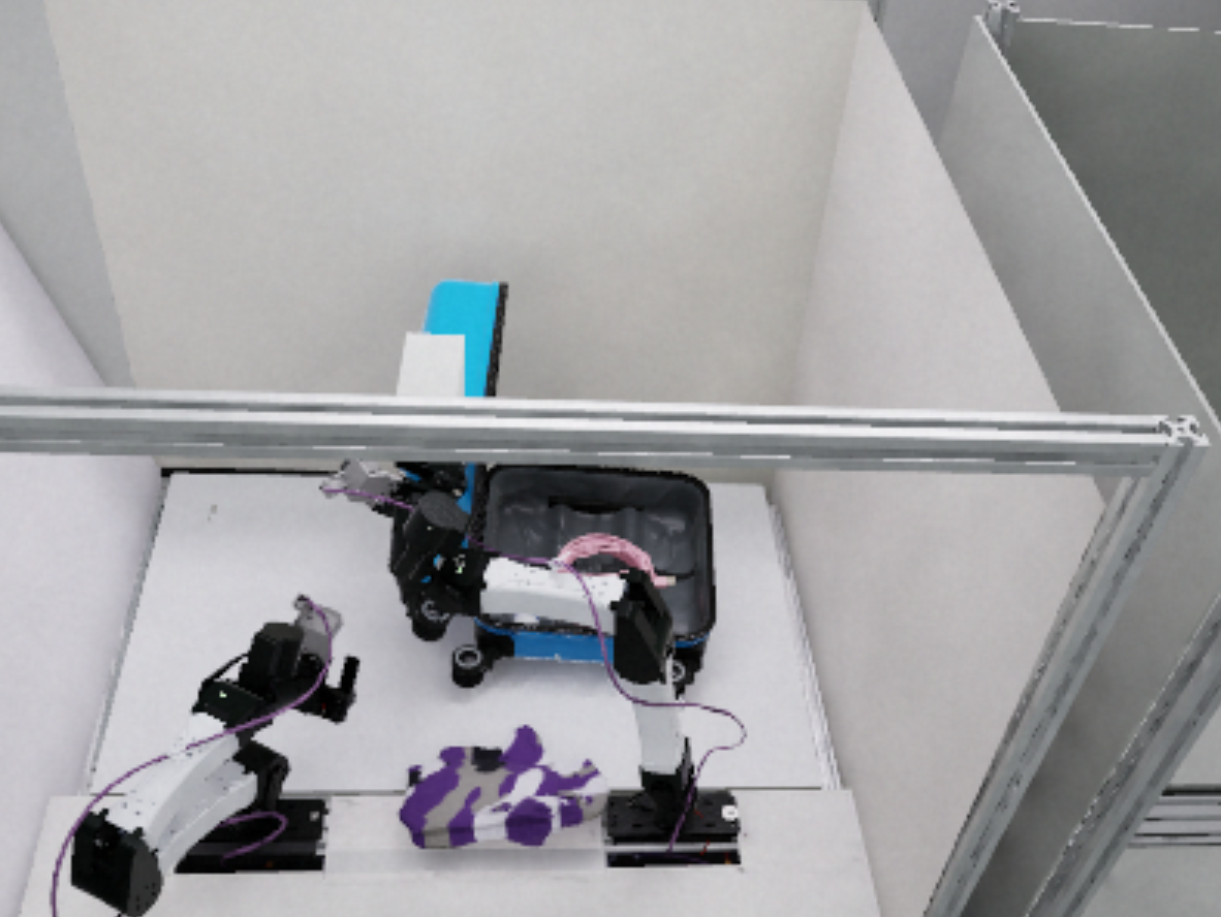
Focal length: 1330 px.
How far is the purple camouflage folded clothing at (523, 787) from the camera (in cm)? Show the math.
Actual span ≈ 30.3 cm
Opposite edges: (403, 821), (594, 768)
Span in the image = √((594 - 403)² + (821 - 768)²) = 198 px
Distance from the camera = focal length · actual span / span in the image = 1330 · 30.3 / 198 = 203.5 cm
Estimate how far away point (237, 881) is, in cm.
186.4
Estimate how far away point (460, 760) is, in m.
2.02
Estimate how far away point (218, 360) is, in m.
2.30
